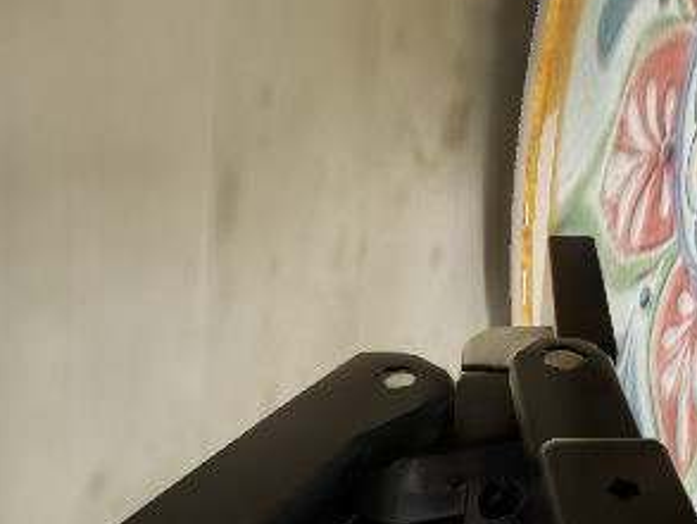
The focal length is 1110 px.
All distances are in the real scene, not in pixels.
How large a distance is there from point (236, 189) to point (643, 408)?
14.1 centimetres

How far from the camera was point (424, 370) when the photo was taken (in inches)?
4.76

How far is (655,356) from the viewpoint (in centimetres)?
27.3

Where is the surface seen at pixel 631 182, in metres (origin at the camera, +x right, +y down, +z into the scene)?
(0.064, -0.018, 0.244)

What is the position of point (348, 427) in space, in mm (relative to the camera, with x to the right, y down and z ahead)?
(0, 16, 111)

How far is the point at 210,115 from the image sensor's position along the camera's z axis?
0.157 m

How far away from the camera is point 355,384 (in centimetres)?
11.8

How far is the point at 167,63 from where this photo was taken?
0.150 metres

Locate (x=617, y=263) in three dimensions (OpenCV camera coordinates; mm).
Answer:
(60, 0, 241)

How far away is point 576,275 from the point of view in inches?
5.88

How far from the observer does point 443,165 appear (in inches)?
7.90

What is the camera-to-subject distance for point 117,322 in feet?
0.501

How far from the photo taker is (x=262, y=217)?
0.169 metres
